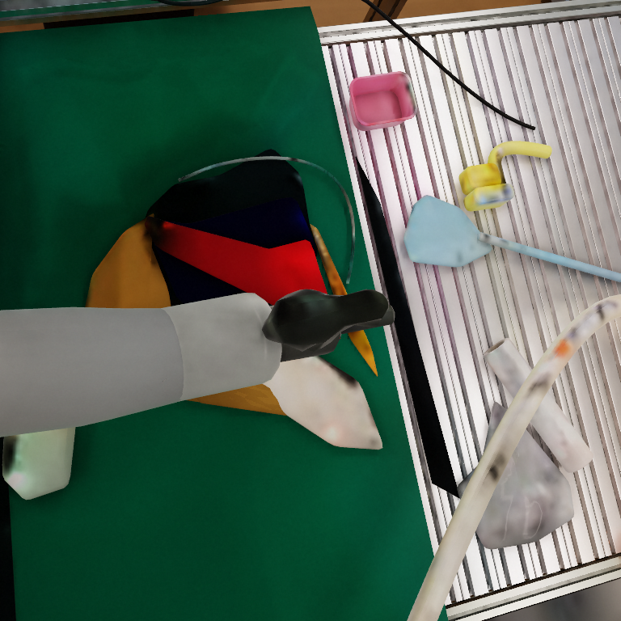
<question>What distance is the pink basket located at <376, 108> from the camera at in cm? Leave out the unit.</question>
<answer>116.5</answer>
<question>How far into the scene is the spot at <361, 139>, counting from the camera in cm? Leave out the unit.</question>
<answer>115.6</answer>
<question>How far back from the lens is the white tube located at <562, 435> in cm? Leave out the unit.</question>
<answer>109.2</answer>
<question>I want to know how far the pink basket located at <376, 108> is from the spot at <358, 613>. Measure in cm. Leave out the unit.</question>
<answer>75.7</answer>
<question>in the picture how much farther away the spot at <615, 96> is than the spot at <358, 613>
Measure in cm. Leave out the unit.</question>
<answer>23.9</answer>
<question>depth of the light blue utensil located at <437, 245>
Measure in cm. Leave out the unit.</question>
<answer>112.7</answer>
